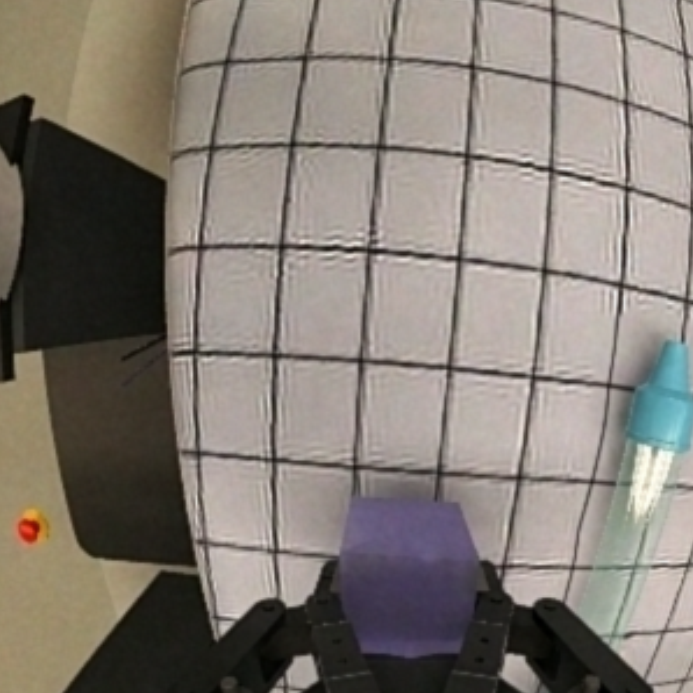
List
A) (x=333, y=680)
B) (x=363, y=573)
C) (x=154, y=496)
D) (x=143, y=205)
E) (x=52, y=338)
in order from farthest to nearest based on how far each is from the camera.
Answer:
1. (x=154, y=496)
2. (x=143, y=205)
3. (x=52, y=338)
4. (x=363, y=573)
5. (x=333, y=680)

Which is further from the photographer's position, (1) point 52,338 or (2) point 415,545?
(1) point 52,338

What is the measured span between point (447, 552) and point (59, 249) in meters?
0.280

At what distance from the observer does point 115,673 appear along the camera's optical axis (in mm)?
386

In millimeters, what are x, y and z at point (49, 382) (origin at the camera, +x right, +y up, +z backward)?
(-616, -42, -839)

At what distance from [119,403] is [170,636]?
0.481 meters

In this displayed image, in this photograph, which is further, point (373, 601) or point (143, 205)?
point (143, 205)

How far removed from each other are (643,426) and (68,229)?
13.44 inches

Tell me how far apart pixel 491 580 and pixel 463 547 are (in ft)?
0.080

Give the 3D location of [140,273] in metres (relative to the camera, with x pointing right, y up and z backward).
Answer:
(-0.170, 0.066, -0.363)

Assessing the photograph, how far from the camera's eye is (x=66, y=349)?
2.722 feet

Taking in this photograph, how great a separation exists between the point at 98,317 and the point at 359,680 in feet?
0.980

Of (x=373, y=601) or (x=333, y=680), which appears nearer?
(x=333, y=680)

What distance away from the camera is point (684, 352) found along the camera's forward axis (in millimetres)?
168

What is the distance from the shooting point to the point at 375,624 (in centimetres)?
14.6

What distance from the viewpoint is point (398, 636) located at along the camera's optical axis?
0.477ft

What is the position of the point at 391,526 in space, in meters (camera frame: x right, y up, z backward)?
(0.017, -0.068, -0.166)

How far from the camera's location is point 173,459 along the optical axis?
0.818 meters

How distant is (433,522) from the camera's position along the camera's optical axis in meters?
0.171

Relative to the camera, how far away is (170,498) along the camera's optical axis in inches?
32.44

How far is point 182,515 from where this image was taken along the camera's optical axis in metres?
0.824

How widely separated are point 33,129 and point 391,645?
12.98 inches

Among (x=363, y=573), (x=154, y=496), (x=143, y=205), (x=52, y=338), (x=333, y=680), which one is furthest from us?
(x=154, y=496)
